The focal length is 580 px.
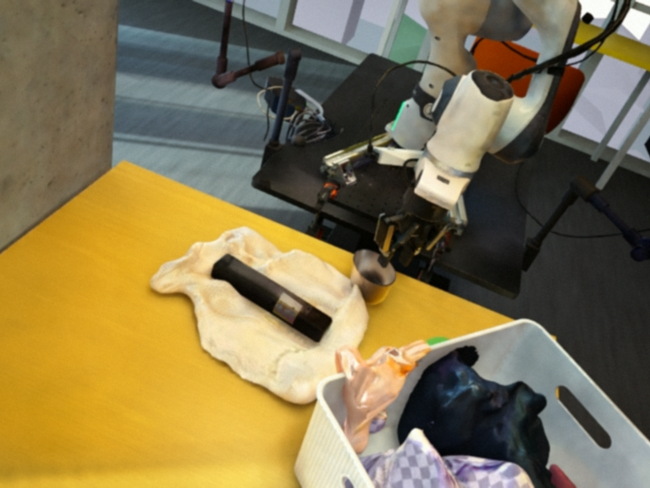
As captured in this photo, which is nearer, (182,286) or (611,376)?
(182,286)

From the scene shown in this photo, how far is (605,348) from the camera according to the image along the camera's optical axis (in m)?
2.30

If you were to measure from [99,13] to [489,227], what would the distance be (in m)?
0.91

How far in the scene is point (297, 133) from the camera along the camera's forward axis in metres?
1.44

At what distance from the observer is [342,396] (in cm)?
70.3

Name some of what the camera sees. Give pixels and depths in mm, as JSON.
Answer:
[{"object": "black box", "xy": [255, 288], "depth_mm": 916}, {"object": "metal cup", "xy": [366, 272], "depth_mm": 1066}, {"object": "peach cloth", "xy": [378, 382], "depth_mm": 678}]

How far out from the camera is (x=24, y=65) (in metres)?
0.79

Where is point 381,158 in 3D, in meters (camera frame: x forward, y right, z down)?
(0.934, 0.091, -0.137)

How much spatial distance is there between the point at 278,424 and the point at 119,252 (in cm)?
39.7

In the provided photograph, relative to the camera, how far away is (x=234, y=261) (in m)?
0.95

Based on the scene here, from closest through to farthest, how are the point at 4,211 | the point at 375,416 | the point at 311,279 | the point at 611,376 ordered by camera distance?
the point at 375,416 < the point at 4,211 < the point at 311,279 < the point at 611,376

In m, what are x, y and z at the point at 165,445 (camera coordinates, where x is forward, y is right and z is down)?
(0.729, -0.199, 0.251)

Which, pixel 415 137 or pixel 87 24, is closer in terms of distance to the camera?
pixel 87 24

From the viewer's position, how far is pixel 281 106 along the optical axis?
128.1 centimetres

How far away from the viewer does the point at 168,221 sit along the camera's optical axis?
1055mm

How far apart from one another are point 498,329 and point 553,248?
214.0 centimetres

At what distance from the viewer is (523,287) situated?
8.097ft

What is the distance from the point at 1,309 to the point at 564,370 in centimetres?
79.5
